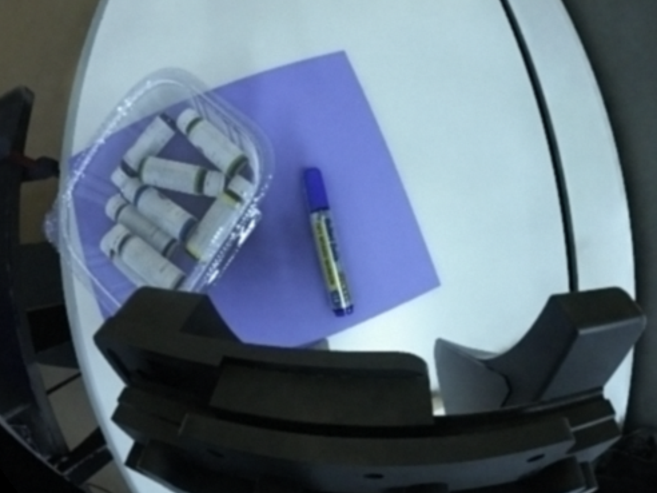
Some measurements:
(1) vertical offset of the clear plastic container at x=138, y=194 from the tool axis in the gripper's frame? Tell me briefly.
Solution: Should be 6.3cm up.
(2) How far should I advance the hand so its fingertips are level with the marker at x=339, y=277? Tell me briefly.
Solution: About 9.7cm along the axis.
(3) Checking alignment with the clear plastic container at x=138, y=194: does the arm go left or right? Tell me briefly.
Solution: Easy: left.
(4) quick check: the marker at x=339, y=277 left or right of the tool tip
Answer in a sentence.
Solution: The answer is left.
